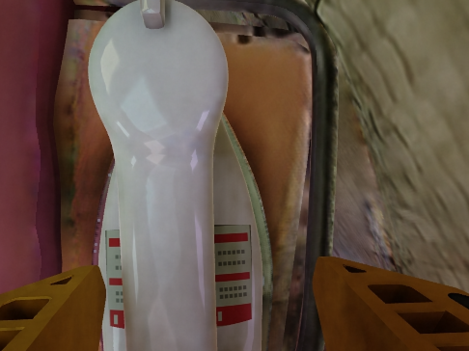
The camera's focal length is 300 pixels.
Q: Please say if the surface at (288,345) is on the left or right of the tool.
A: right
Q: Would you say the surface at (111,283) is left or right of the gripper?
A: left
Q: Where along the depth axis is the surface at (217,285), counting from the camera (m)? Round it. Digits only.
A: 0.15
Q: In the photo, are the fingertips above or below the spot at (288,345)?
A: Above
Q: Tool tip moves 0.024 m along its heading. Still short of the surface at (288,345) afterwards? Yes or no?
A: Yes
